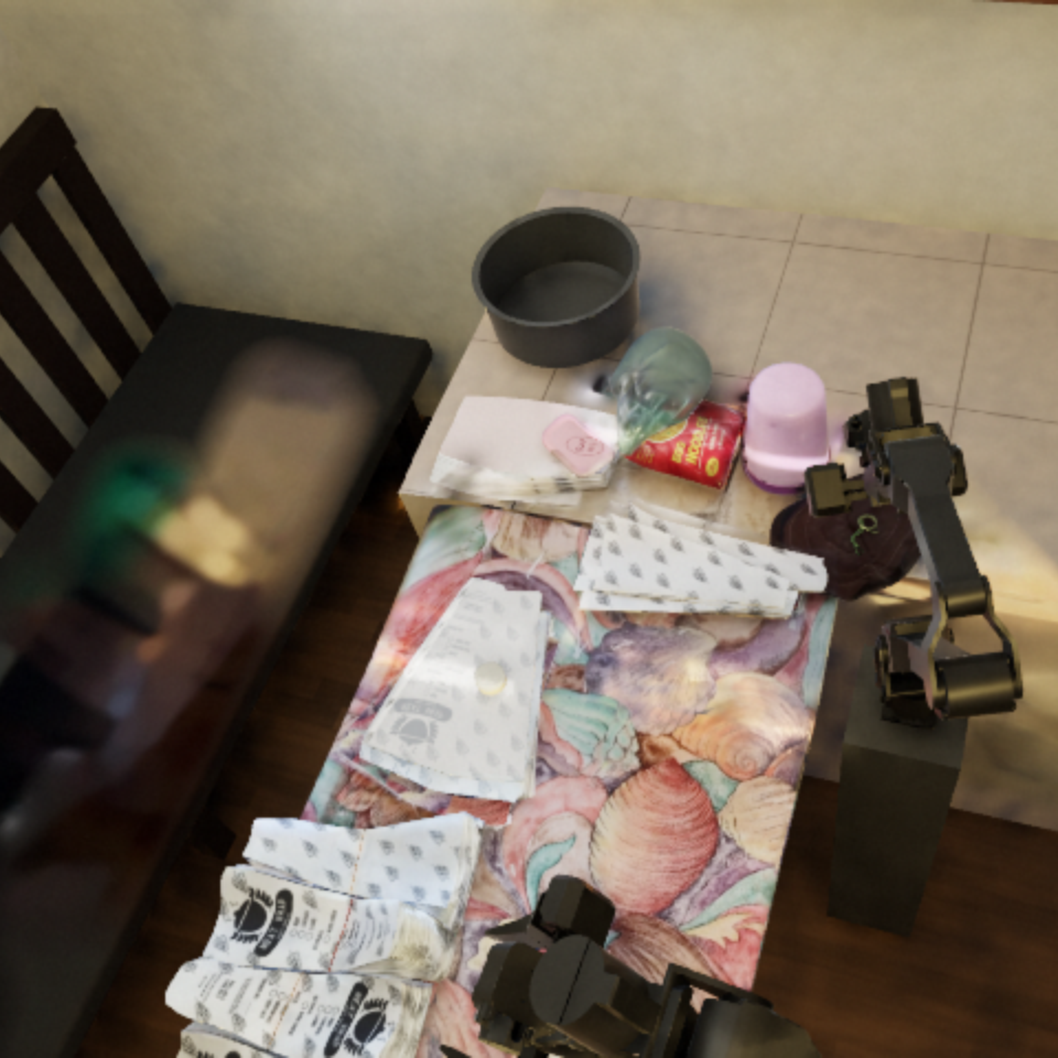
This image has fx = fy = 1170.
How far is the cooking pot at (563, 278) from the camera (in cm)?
176.9
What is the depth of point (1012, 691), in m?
1.07
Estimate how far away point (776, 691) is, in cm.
147.2
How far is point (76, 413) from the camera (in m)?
2.50
